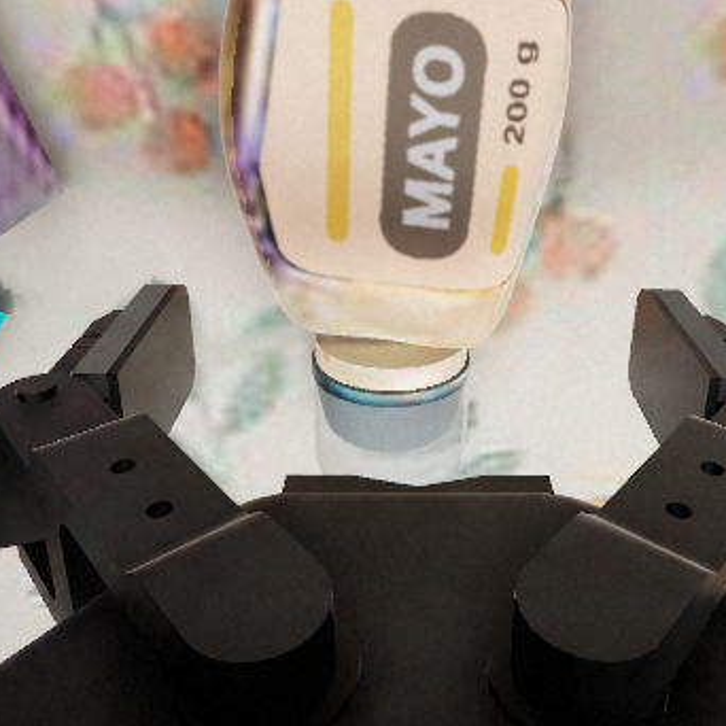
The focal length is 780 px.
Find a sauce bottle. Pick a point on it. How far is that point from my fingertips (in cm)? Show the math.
Where the fingertips would meet: pixel (413, 319), depth ≈ 15.6 cm
Sauce bottle: pixel (408, 234), depth ≈ 18.0 cm
Ahead = object depth - fingertip depth = 18.0 - 15.6 = 2.4 cm
Right of the fingertips ≈ -0.1 cm
Down from the fingertips ≈ -1.8 cm
Distance = sqrt(ahead^2 + right^2 + down^2) = sqrt(2.4^2 + (-0.1)^2 + (-1.8)^2) = 3.0 cm
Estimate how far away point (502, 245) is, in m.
0.185
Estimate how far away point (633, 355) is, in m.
0.151
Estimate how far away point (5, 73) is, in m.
0.199
